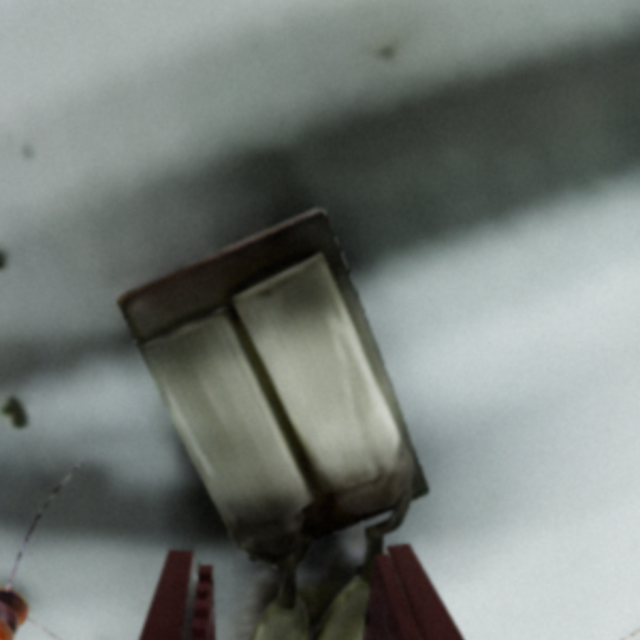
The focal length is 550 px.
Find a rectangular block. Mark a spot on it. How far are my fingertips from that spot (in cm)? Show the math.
Where the fingertips would meet: at (289, 606), depth ≈ 7.5 cm
Rectangular block: at (254, 400), depth ≈ 10.1 cm
Ahead = object depth − fingertip depth = 10.1 − 7.5 = 2.6 cm
Right of the fingertips ≈ -0.5 cm
Down from the fingertips ≈ -2.8 cm
Distance = √(ahead² + right² + down²) = √(2.6² + (-0.5)² + (-2.8)²) = 3.9 cm
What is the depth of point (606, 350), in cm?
11.3
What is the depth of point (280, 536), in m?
0.105
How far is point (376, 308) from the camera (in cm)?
11.2
